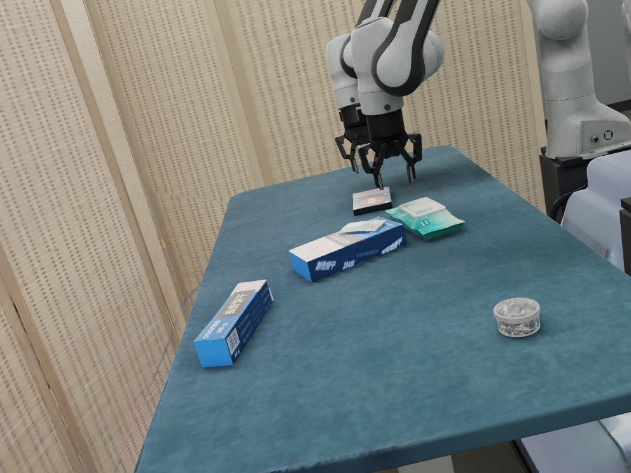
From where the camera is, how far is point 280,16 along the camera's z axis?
2.182 metres

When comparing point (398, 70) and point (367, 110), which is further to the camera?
point (367, 110)

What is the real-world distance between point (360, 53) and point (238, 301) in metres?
0.539

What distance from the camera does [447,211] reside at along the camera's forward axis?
132.3 cm

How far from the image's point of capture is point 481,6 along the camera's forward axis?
216.3cm

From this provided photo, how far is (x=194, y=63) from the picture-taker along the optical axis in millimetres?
2224

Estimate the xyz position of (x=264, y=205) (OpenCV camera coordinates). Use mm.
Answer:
(-145, -88, 1823)

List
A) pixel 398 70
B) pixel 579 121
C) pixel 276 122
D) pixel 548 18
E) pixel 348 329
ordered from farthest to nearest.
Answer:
pixel 276 122, pixel 579 121, pixel 548 18, pixel 398 70, pixel 348 329

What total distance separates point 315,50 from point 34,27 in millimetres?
935

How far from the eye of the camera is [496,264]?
42.62 inches

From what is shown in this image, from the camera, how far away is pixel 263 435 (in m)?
0.776

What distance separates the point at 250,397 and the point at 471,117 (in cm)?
169.0

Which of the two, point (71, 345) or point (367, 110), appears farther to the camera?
point (71, 345)

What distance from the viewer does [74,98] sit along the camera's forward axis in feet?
5.732

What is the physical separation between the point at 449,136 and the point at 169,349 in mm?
1230

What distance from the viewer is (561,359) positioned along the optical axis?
2.560 feet

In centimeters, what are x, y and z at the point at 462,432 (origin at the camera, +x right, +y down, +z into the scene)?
(16.2, 21.6, 69.8)

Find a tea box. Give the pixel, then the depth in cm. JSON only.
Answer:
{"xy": [362, 206], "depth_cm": 152.8}
